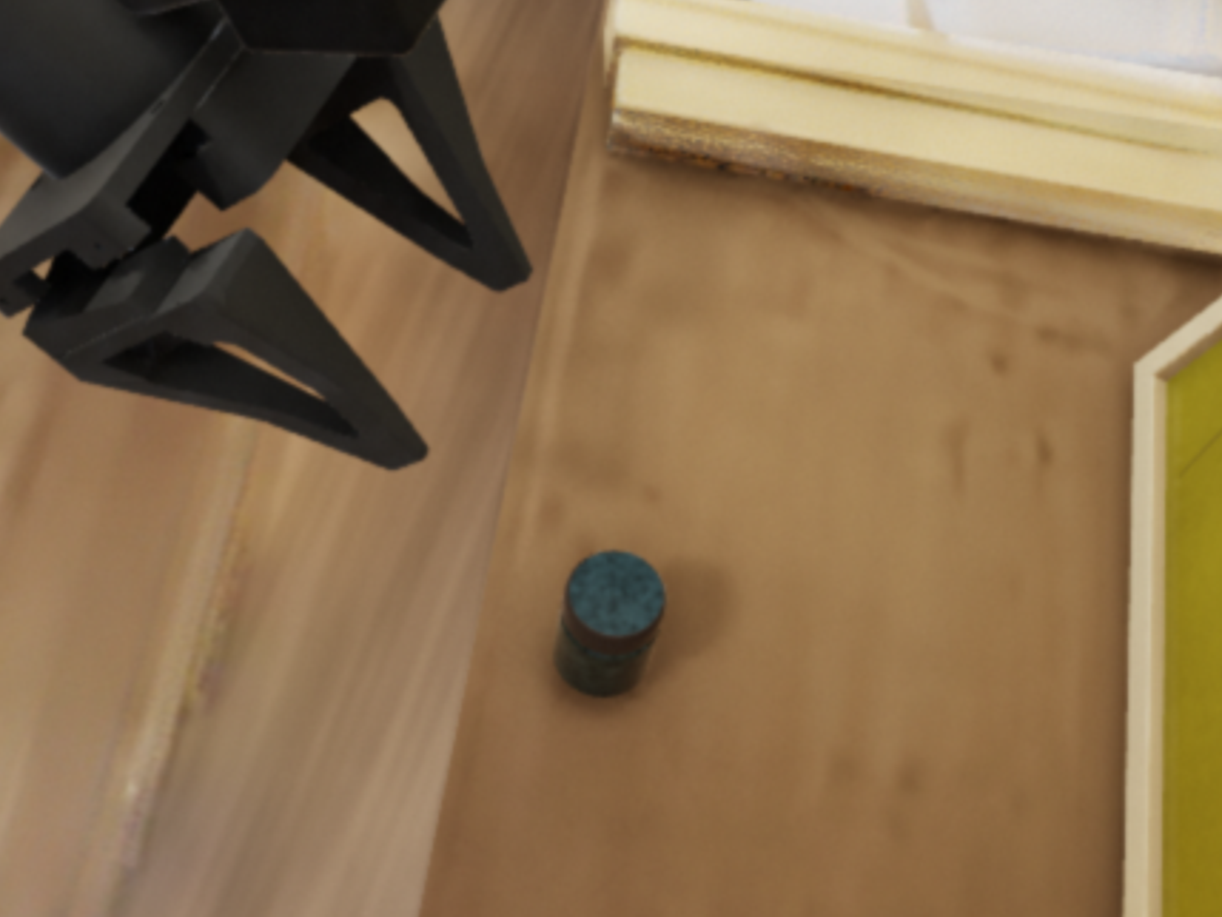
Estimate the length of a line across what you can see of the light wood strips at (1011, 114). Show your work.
Actual span: about 5.5 cm
Edges: (995, 216), (1023, 46)
Span in the image = sqrt((1023 - 995)^2 + (216 - 46)^2) = 172 px
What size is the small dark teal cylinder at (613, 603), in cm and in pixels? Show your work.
Actual span: about 2.6 cm
Edges: (613, 550), (613, 654)
Span in the image = 654 - 550 = 104 px
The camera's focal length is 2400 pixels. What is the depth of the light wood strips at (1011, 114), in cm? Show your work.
Depth = focal length * actual span / span in the image = 2400 * 5.5 / 172 = 76.7 cm
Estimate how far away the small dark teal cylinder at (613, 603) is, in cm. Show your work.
Depth = focal length * actual span / span in the image = 2400 * 2.6 / 104 = 60.0 cm
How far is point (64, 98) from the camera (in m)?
0.507
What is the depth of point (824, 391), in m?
0.688
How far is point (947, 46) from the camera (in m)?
0.738
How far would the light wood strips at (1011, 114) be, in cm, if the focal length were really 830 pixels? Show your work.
Depth = focal length * actual span / span in the image = 830 * 5.5 / 172 = 26.5 cm
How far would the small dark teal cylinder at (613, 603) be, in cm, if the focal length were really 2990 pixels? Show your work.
Depth = focal length * actual span / span in the image = 2990 * 2.6 / 104 = 74.8 cm
